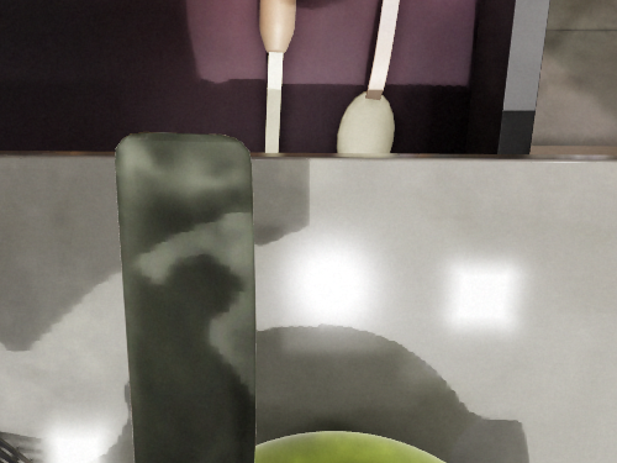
camera-to-spoon at <364, 119> distance:
353 millimeters
extra camera distance the wooden-handled utensil at <284, 10> compared to point <216, 383>:
239 millimeters
range to point <144, 248>:
71 millimeters
viewer distance to point <532, 91>:
316 millimeters
closer one (point <391, 448>, point <588, 64>):
point <391, 448>
point <283, 137> depth estimate:
359 millimeters
point <486, 12> camera depth:
343 millimeters
3D distance between the spoon at <364, 119> and the wooden-handled utensil at <284, 10>:
84 millimeters
